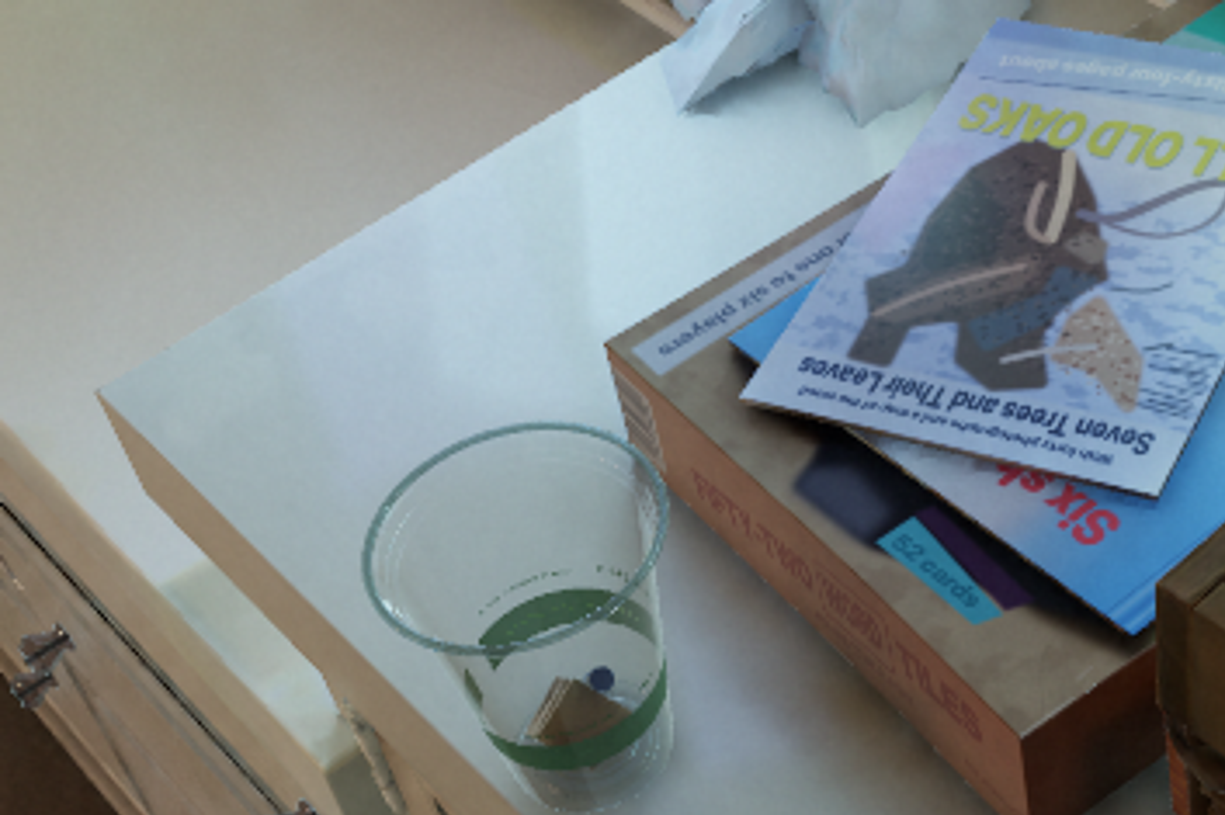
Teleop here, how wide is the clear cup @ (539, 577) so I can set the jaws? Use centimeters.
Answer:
8.6 centimetres
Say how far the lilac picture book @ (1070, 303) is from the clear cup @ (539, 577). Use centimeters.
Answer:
20.6 centimetres
